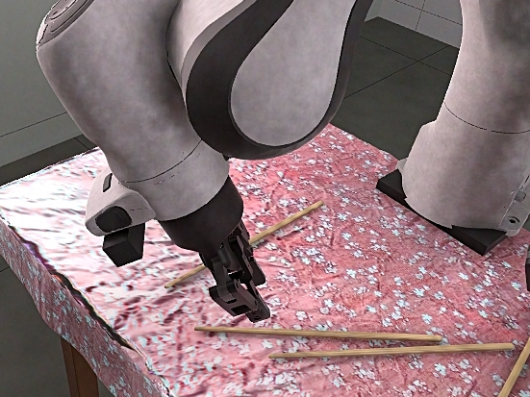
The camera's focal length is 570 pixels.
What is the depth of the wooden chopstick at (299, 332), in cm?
61.1
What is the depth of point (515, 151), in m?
0.684
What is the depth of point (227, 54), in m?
0.315
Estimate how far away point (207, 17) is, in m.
0.343
